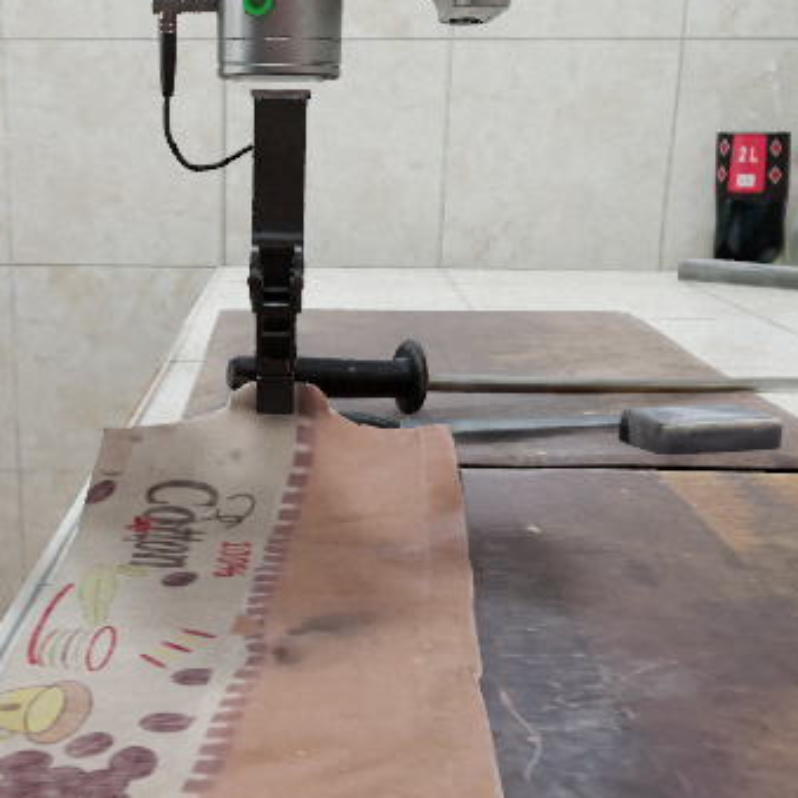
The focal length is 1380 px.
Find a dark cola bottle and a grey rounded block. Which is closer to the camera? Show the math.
Dark cola bottle: at (737, 180), depth ≈ 187.0 cm
Grey rounded block: at (688, 436), depth ≈ 77.8 cm
Compare the depths: 77.8 < 187.0
Answer: grey rounded block
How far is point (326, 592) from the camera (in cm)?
54.6
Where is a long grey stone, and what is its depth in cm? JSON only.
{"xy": [728, 269], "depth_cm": 184.2}
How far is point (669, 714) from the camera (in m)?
0.45
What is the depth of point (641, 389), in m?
0.94
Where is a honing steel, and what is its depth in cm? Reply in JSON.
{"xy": [410, 391], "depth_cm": 88.5}
